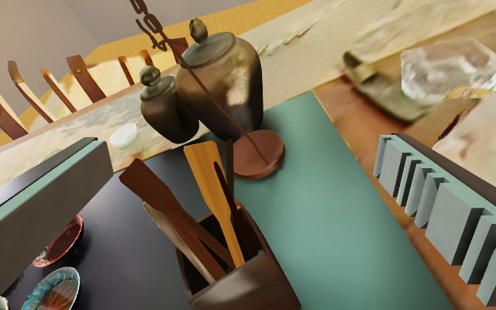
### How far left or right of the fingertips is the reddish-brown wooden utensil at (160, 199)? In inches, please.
Left 2.5 inches.

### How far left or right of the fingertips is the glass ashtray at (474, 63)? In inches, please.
Right 11.0 inches.

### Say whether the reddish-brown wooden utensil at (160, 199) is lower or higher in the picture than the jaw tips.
Lower.

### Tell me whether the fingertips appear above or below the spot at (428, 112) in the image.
Below.

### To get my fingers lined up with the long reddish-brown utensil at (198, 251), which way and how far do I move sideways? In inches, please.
Left 1.6 inches.

